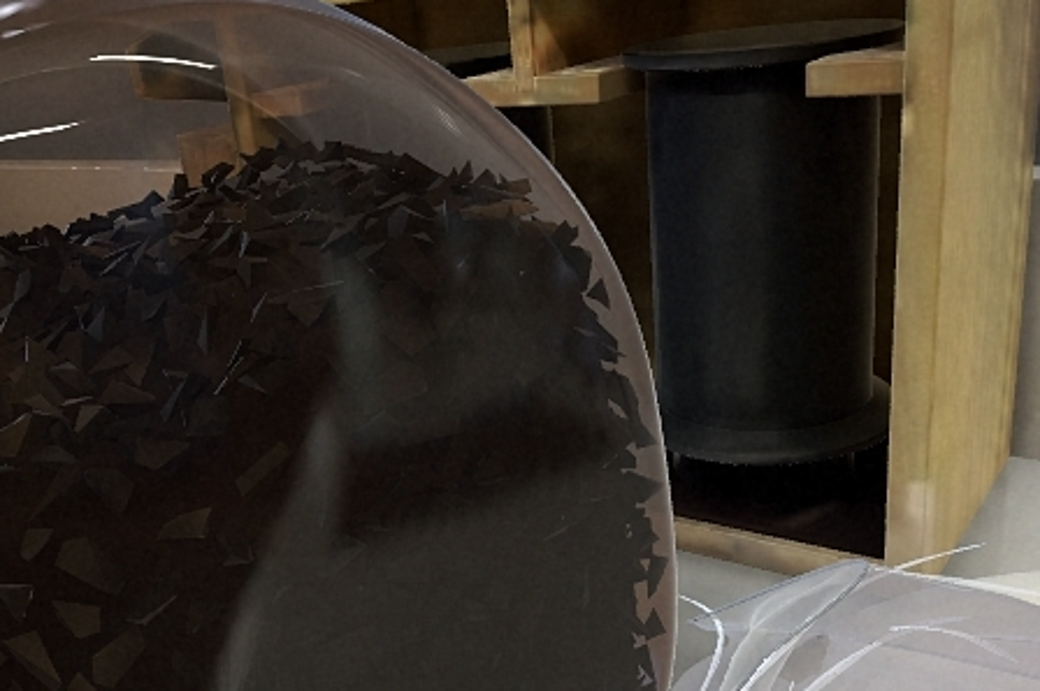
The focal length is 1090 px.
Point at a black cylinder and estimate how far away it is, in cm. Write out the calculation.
Location: (760, 265)
Edges: (760, 25), (808, 497)
Apparent span = √((808 - 760)² + (497 - 25)²) = 474 px
True span ≈ 15.2 cm
Distance = focal length × true span / apparent span = 1090 × 15.2 / 474 = 35.0 cm
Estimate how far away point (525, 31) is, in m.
0.338
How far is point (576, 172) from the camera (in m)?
0.468
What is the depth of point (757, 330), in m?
0.340
